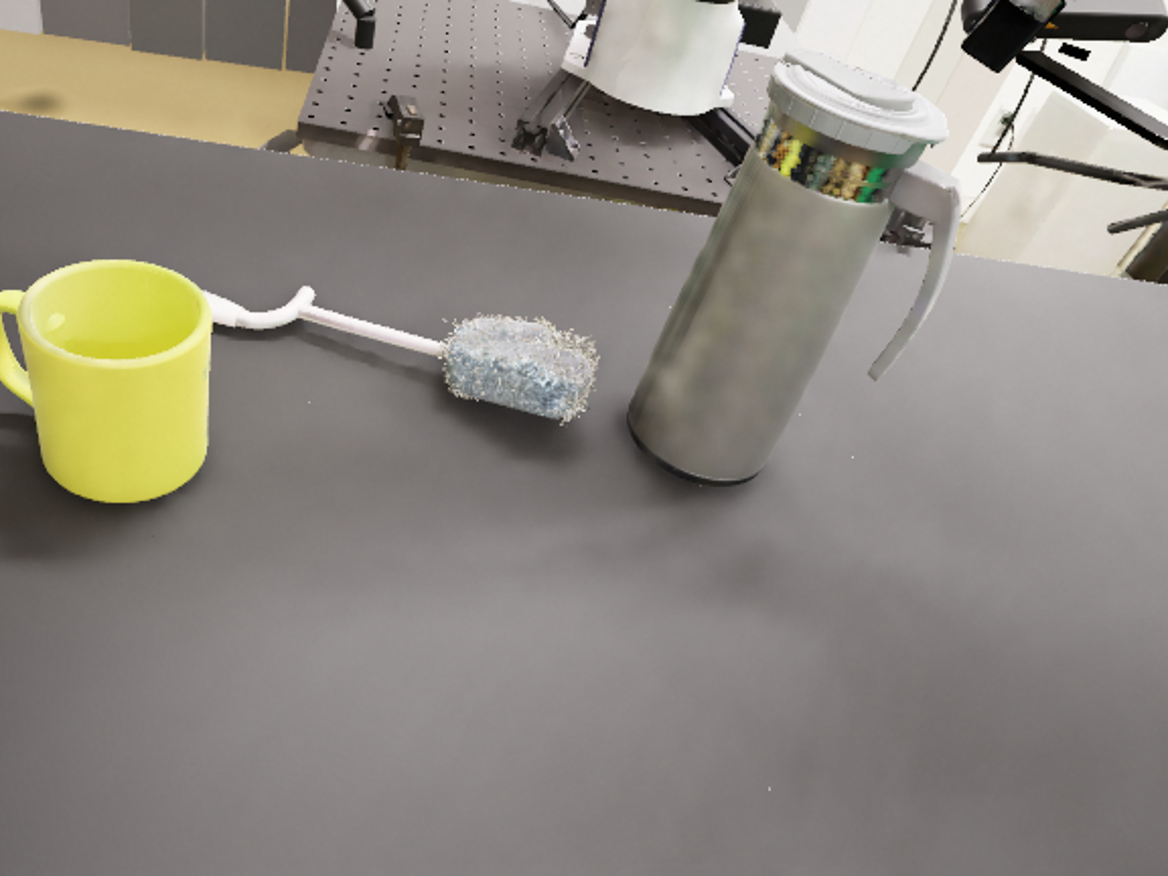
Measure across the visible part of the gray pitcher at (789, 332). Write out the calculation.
True span ~ 21.4 cm
Opposite edges: (717, 486), (875, 152)
Span in pixels = sqrt((875 - 717)**2 + (486 - 152)**2) = 369 px
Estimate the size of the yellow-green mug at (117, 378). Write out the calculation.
True span ~ 12.3 cm
Opposite edges: (73, 265), (162, 494)
Span in pixels = sqrt((162 - 73)**2 + (494 - 265)**2) = 246 px
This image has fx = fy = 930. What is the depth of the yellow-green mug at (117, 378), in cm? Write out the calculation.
Distance = focal length * true span / span in pixels = 930 * 12.3 / 246 = 46.5 cm
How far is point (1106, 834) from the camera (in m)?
0.449
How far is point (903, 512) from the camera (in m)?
0.600
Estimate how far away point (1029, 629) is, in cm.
54.3
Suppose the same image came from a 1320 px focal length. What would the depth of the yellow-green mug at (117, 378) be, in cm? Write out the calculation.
Distance = focal length * true span / span in pixels = 1320 * 12.3 / 246 = 66.0 cm
